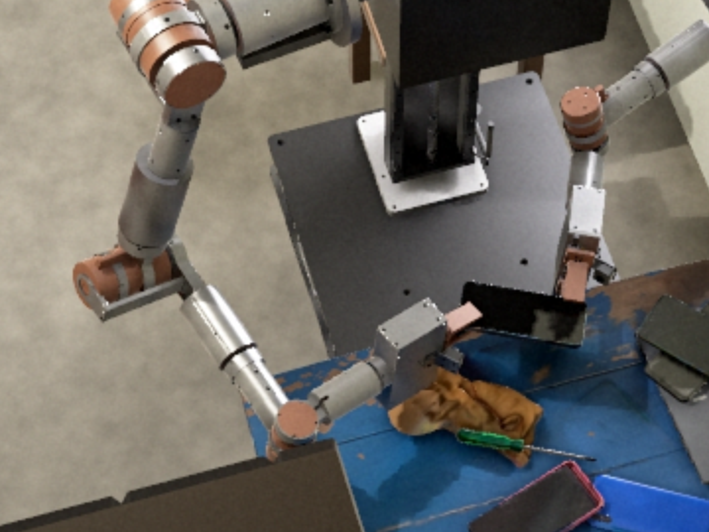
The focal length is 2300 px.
point x=660, y=257 camera distance: 4.11 meters
sensor-to-blue phone at x=676, y=519 distance: 3.02 meters
point x=203, y=515 observed depth: 1.68 meters
3D distance between point x=660, y=257 and the black phone at x=664, y=375: 1.02 meters
